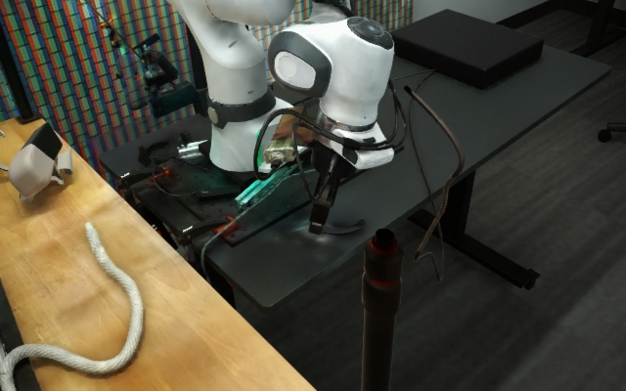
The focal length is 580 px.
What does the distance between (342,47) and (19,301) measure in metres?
0.66

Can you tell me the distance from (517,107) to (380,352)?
1.00m

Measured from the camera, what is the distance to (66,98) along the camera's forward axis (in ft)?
5.71

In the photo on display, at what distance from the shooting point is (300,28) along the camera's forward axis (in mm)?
810

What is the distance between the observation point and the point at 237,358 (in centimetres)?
85.0

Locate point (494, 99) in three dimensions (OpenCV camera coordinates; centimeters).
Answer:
(44.3, -23.5, 141.7)

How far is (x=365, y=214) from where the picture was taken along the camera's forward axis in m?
1.08

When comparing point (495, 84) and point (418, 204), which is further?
point (495, 84)

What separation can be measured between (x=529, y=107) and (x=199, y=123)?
0.79 meters

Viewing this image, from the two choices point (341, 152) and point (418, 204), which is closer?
point (341, 152)

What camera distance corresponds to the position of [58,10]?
1625 mm

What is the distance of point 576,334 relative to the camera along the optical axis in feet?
5.82

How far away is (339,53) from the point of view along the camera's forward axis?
2.556 ft

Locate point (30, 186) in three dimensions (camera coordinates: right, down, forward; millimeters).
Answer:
(-523, -17, 1074)

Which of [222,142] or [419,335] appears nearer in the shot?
[222,142]

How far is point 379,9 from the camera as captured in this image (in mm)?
2514

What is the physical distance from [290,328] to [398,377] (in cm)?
36.2
